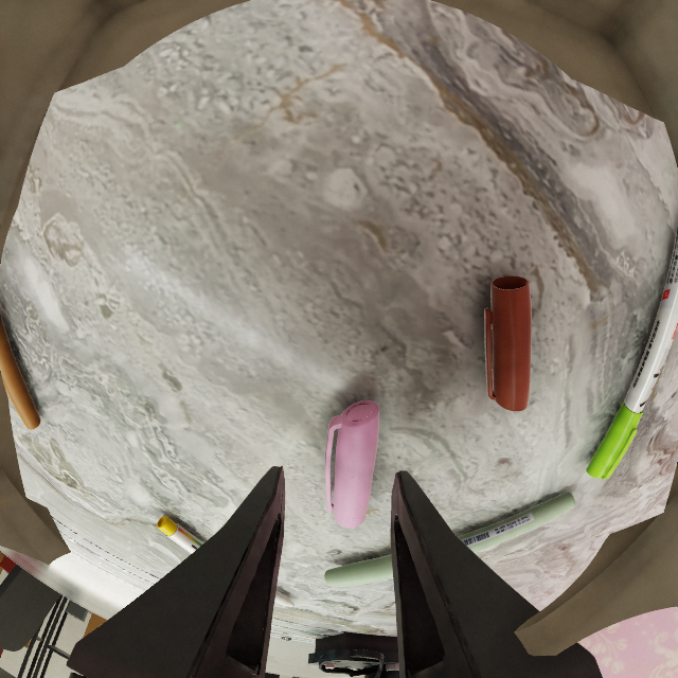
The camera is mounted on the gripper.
Prompt: What is the distance between the camera and the reddish-brown pen cap seen at (510, 396) in centimeters?
Response: 8.9

Prompt: What depth does the camera see the pale green pen cap seen at (341, 580) at in centimeters?
Response: 14.5

Prompt: What distance is the bright green pen cap seen at (616, 446) from the camera at in centimeters?
Response: 10.3

Prompt: Estimate the distance between the camera and the white pen seen at (668, 303). Give it in centimeters.
Response: 7.7

Prompt: is the spot at pixel (591, 183) nearer to camera compared to the spot at pixel (28, 361)
Answer yes or no.
Response: yes

Prompt: Of the two, the spot at pixel (566, 571) and the pink pen cap seen at (349, 491), which one is farther back?
Response: spot at pixel (566, 571)

